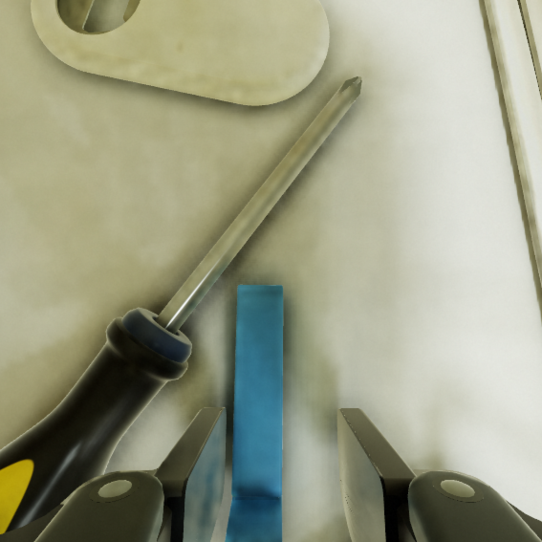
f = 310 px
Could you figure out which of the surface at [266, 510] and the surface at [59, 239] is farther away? Checking the surface at [266, 510] against the surface at [59, 239], the farther from the camera turns out to be the surface at [59, 239].
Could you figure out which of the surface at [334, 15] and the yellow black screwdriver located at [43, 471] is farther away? Checking the surface at [334, 15] against the yellow black screwdriver located at [43, 471], the farther from the camera turns out to be the surface at [334, 15].
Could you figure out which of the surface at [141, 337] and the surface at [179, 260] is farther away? Checking the surface at [141, 337] against the surface at [179, 260], the farther from the camera turns out to be the surface at [179, 260].
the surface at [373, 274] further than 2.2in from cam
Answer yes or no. yes
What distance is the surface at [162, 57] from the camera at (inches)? The distance between the camera and the surface at [162, 57] comes out to 3.9in.
